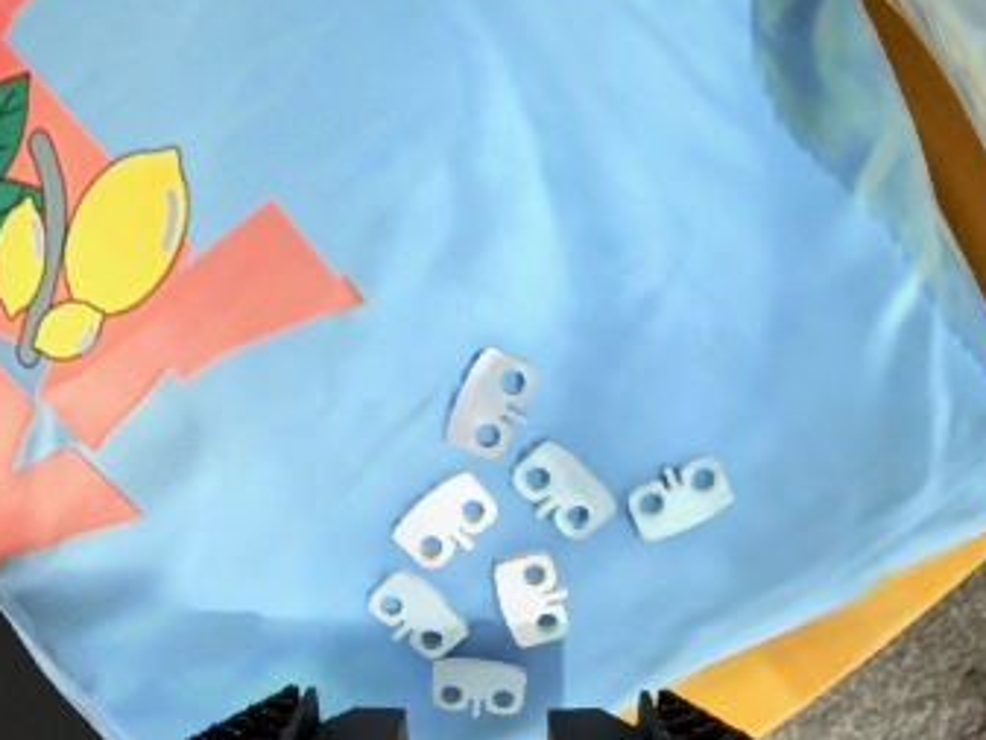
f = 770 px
the small white plastic plate at (680, 513) L/R of the gripper: Right
L/R of point (162, 378) w.r.t. gripper: Left
Vertical fingertip aim correction toward the small white plastic plate at (680, 513) (wrist cam): Up
EE-frame vertical error point (162, 378): Up 57 mm
forward reach from the fingertips to the small white plastic plate at (680, 513): 19 mm
